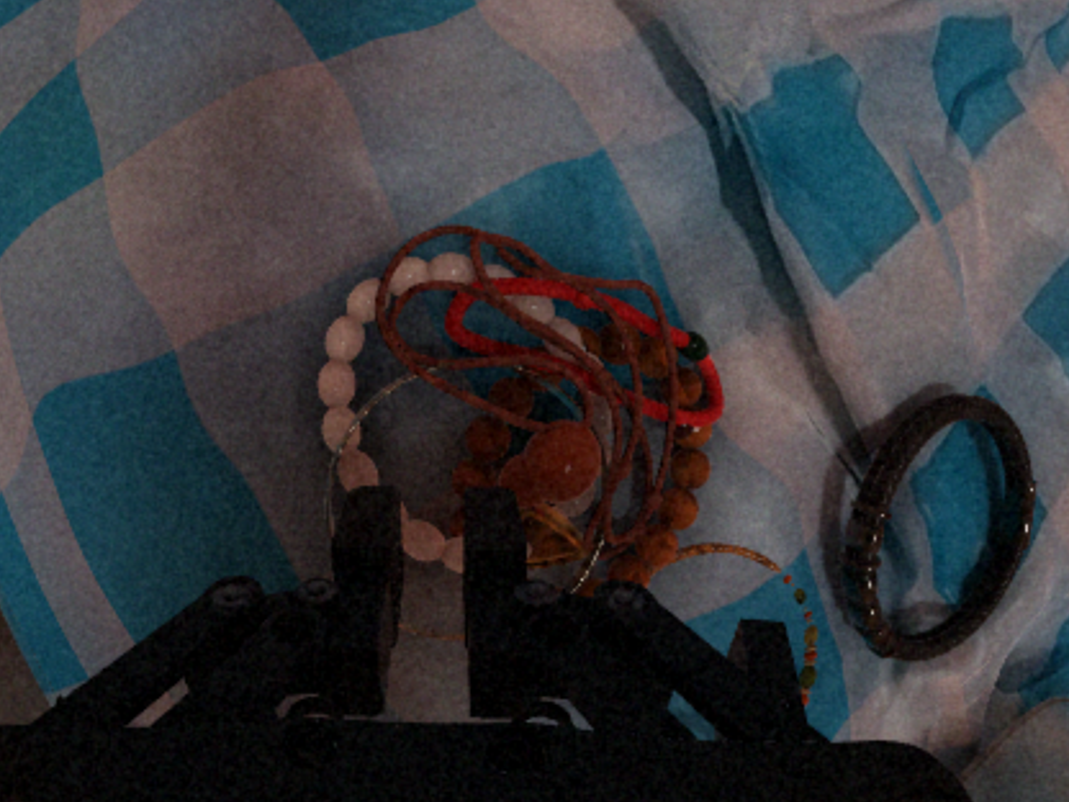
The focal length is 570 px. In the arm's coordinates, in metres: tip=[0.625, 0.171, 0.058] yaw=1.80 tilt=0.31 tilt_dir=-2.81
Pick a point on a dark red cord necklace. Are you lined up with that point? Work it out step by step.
Dark red cord necklace: at (566, 453)
Spot straight below the gripper: (442, 497)
Offset right in the image ~ 0.023 m
Offset up in the image ~ 0.012 m
Image right, in the arm's axes = (cos(yaw), sin(yaw)) = (cos(1.80), sin(1.80)) = (-0.227, 0.974)
Image up, in the arm's axes = (-sin(yaw), cos(yaw)) = (-0.974, -0.227)
Move = offset right * image right + offset up * image up = 0.023 * (-0.227, 0.974) + 0.012 * (-0.974, -0.227) = (-0.017, 0.020) m
New position = tip + move = (0.625, 0.171) + (-0.017, 0.020) = (0.608, 0.191) m
Distance to move = sqrt((-0.017)**2 + 0.020**2) = 0.026 m
Lined up (within 0.02 m)? 0.026 >= 0.02, so no
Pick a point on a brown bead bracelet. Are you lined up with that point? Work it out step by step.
Brown bead bracelet: at (687, 474)
Spot straight below the gripper: (442, 497)
Offset right in the image ~ 0.057 m
Offset up in the image ~ 0.005 m
Image right, in the arm's axes = (cos(yaw), sin(yaw)) = (cos(1.80), sin(1.80)) = (-0.227, 0.974)
Image up, in the arm's axes = (-sin(yaw), cos(yaw)) = (-0.974, -0.227)
Move = offset right * image right + offset up * image up = 0.057 * (-0.227, 0.974) + 0.005 * (-0.974, -0.227) = (-0.018, 0.054) m
New position = tip + move = (0.625, 0.171) + (-0.018, 0.054) = (0.607, 0.225) m
Distance to move = sqrt((-0.018)**2 + 0.054**2) = 0.057 m
Lined up (within 0.02 m)? 0.057 >= 0.02, so no
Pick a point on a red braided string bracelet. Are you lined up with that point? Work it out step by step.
Red braided string bracelet: at (700, 350)
Spot straight below the gripper: (442, 497)
Offset right in the image ~ 0.060 m
Offset up in the image ~ 0.033 m
Image right, in the arm's axes = (cos(yaw), sin(yaw)) = (cos(1.80), sin(1.80)) = (-0.227, 0.974)
Image up, in the arm's axes = (-sin(yaw), cos(yaw)) = (-0.974, -0.227)
Move = offset right * image right + offset up * image up = 0.060 * (-0.227, 0.974) + 0.033 * (-0.974, -0.227) = (-0.046, 0.051) m
New position = tip + move = (0.625, 0.171) + (-0.046, 0.051) = (0.579, 0.222) m
Distance to move = sqrt((-0.046)**2 + 0.051**2) = 0.069 m
Lined up (within 0.02 m)? 0.069 >= 0.02, so no
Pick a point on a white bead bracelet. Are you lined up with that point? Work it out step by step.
White bead bracelet: at (340, 353)
Spot straight below the gripper: (442, 497)
Offset right in the image ~ -0.021 m
Offset up in the image ~ 0.032 m
Image right, in the arm's axes = (cos(yaw), sin(yaw)) = (cos(1.80), sin(1.80)) = (-0.227, 0.974)
Image up, in the arm's axes = (-sin(yaw), cos(yaw)) = (-0.974, -0.227)
Move = offset right * image right + offset up * image up = -0.021 * (-0.227, 0.974) + 0.032 * (-0.974, -0.227) = (-0.026, -0.028) m
New position = tip + move = (0.625, 0.171) + (-0.026, -0.028) = (0.599, 0.143) m
Distance to move = sqrt((-0.026)**2 + (-0.028)**2) = 0.038 m
Lined up (within 0.02 m)? 0.038 >= 0.02, so no
